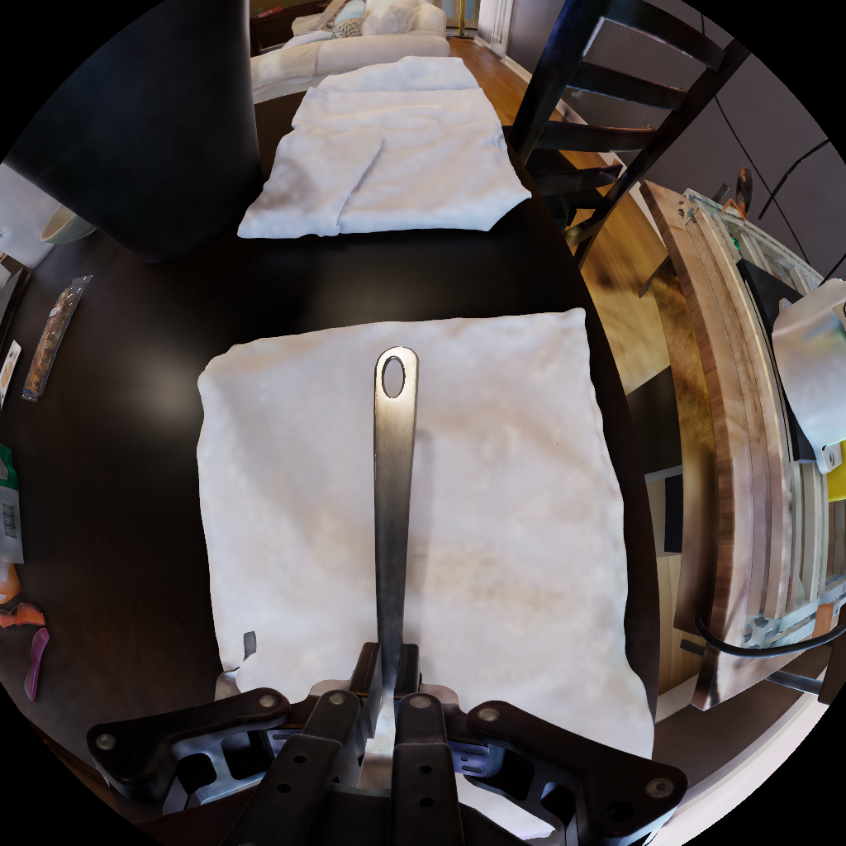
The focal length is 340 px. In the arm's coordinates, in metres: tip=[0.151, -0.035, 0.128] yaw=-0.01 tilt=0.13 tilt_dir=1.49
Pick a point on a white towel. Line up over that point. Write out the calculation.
White towel: at (434, 167)
Where the gripper would land: (398, 631)
Error right in the image ≈ 0.025 m
Error up in the image ≈ 0.358 m
Image right, in the arm's axes = (cos(yaw), sin(yaw)) = (cos(-0.01), sin(-0.01)) = (1.000, -0.010)
Image up, in the arm's axes = (-sin(yaw), cos(yaw)) = (0.010, 1.000)
Move = error right * image right + error up * image up = 0.025 * (1.000, -0.010) + 0.358 * (0.010, 1.000) = (0.029, 0.358) m
Target = tip + move = (0.151, -0.035) + (0.029, 0.358) = (0.180, 0.323) m
Length of the move = sqrt(0.029^2 + 0.358^2) = 0.359 m
Lined up before moving (within 0.02 m)? 0.359 >= 0.02, so no
